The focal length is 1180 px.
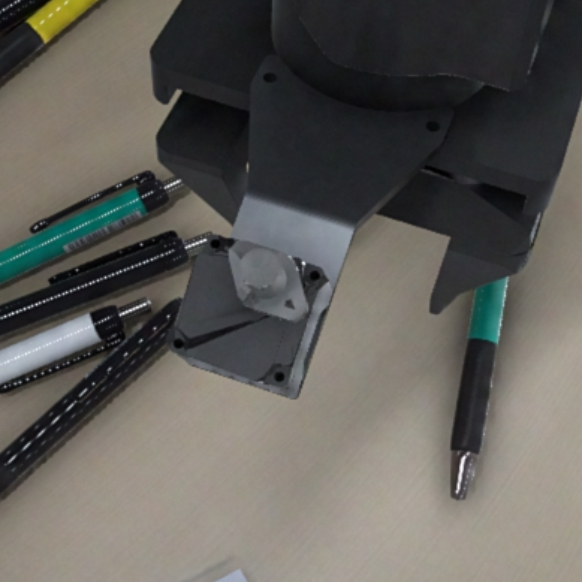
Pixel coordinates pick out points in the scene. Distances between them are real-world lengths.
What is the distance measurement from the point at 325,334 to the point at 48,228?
10.9 cm

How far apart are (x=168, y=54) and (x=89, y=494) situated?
7.06 inches

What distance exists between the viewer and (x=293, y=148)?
0.867 ft

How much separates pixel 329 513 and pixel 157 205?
0.408 feet

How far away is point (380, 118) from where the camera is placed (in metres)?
0.27

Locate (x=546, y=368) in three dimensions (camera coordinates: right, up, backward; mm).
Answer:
(89, -27, -405)

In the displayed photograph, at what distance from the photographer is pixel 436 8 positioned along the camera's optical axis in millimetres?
238

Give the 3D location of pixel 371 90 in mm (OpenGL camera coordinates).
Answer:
(18, 46, -268)

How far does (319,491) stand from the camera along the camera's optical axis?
0.40 m

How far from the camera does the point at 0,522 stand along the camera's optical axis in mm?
406

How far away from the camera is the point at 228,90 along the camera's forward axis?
27.9cm

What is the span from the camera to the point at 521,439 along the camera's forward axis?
1.311 feet

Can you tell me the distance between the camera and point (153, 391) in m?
0.41

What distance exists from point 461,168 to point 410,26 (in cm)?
4.2
